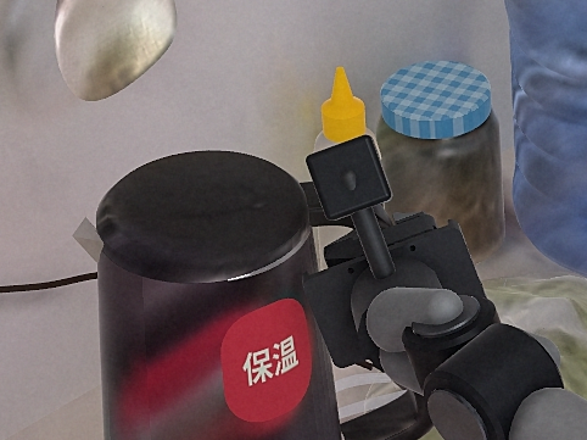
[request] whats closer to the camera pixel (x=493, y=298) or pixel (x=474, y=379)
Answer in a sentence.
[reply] I'd say pixel (x=474, y=379).
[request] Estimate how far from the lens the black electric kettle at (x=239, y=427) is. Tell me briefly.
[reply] 7.6 ft, roughly.
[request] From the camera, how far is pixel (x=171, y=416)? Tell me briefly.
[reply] Close to 7.6 ft.
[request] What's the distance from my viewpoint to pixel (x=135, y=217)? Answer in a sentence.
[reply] I'd estimate 7.5 ft.
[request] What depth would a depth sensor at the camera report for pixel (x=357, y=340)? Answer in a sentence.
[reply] It's 7.5 ft away.
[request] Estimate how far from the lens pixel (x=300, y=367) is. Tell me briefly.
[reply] Estimated at 7.6 ft.
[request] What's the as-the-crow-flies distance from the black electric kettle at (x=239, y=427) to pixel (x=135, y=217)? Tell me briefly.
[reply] About 0.5 ft, straight-line.
